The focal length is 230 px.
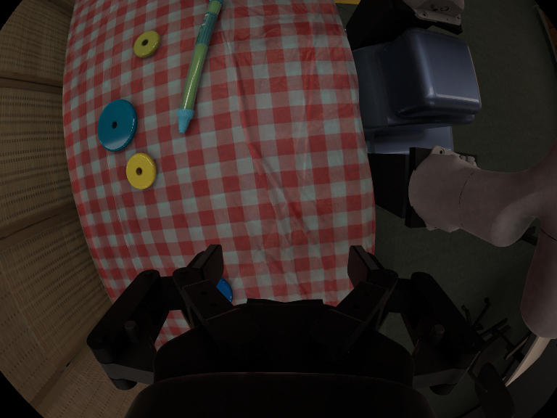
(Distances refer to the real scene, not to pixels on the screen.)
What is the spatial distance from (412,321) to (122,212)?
550 mm

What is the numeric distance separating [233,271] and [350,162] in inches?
12.99

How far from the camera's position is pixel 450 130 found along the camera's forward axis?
734 millimetres

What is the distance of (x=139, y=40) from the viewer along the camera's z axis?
0.33 meters

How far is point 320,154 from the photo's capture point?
0.42m

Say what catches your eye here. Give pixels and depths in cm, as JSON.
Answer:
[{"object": "long green toy", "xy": [194, 78], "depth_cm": 35.3}, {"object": "teal disc", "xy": [121, 115], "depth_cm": 37.4}, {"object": "yellow green disc", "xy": [140, 44], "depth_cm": 33.7}]

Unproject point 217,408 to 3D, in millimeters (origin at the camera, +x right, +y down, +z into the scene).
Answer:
(-8, 26, 21)

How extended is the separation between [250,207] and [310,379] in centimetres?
42.0

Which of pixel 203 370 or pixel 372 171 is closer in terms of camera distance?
pixel 203 370

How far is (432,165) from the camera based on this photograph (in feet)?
1.21

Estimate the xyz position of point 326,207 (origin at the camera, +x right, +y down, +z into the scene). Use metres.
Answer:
(0.093, -0.004, 0.440)

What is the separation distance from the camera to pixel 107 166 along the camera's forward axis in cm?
41.1

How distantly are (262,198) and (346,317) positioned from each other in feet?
1.24

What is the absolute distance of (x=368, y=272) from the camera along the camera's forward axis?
10.9 cm

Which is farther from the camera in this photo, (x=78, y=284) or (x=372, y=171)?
(x=78, y=284)

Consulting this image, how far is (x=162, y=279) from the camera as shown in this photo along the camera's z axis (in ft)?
0.34

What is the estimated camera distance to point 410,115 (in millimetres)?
473
